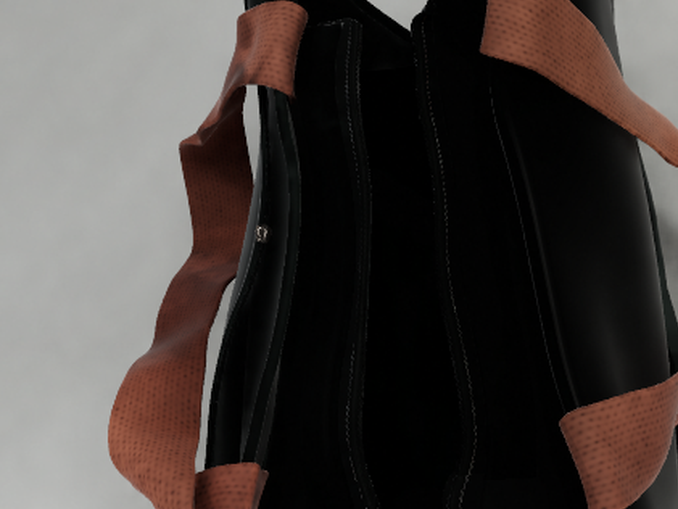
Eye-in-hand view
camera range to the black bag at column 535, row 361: 0.276 m
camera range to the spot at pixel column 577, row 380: 0.269 m
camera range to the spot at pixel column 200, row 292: 0.345 m
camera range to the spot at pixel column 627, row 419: 0.262 m
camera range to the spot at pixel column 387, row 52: 0.339 m
